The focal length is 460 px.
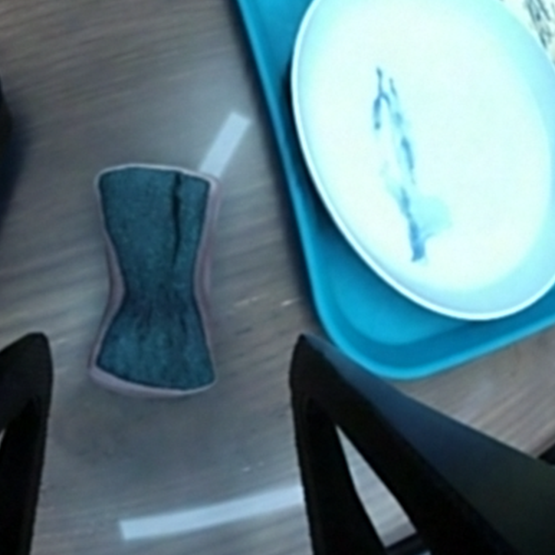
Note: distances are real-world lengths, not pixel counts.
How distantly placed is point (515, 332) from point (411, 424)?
0.187 meters

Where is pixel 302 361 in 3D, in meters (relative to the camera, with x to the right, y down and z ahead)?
(0.006, 0.018, 0.096)

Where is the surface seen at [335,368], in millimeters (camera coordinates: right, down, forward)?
(11, 16, 81)

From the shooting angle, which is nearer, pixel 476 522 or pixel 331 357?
pixel 476 522

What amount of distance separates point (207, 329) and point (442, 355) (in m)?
0.111

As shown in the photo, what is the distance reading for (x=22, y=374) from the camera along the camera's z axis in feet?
0.232

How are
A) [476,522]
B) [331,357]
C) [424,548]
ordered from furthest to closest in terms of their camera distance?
[424,548]
[331,357]
[476,522]

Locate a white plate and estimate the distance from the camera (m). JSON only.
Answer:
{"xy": [419, 151], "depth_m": 0.209}

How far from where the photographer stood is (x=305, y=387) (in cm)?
9.3

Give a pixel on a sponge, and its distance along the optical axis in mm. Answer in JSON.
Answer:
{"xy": [144, 341], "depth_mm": 173}

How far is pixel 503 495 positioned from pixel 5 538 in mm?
81

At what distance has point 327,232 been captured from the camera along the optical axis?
0.209 meters

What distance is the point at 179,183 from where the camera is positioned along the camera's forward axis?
6.77 inches

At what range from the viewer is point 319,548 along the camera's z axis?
81 millimetres

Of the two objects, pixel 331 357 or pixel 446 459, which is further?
pixel 331 357

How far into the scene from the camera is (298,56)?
0.576ft

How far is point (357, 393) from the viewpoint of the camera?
7.1cm

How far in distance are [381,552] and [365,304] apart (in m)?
0.141

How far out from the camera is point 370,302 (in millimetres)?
214
